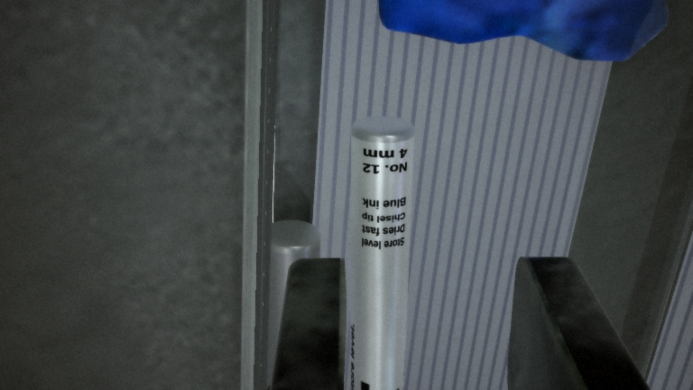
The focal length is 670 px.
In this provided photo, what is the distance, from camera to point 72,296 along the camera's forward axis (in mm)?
156

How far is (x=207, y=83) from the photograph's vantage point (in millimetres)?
141

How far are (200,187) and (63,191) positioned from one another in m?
0.029

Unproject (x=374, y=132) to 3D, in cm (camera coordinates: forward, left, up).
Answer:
(12.9, -0.5, 1.2)

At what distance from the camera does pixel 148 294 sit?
161 mm

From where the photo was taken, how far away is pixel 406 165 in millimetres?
133

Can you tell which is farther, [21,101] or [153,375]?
[153,375]

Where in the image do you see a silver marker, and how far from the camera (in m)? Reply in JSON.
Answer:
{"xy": [380, 245], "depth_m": 0.138}

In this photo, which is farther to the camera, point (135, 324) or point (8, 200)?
point (135, 324)

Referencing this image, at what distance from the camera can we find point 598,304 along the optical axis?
0.071 meters

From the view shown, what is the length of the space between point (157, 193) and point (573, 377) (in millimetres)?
110

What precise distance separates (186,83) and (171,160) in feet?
0.057

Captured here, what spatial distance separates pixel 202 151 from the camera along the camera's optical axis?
0.147 meters

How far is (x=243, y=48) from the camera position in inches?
5.50

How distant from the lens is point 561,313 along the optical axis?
0.227 feet

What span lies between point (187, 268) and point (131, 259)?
0.013 metres

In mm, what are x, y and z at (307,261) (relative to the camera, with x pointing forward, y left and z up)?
(80, 5, -8)
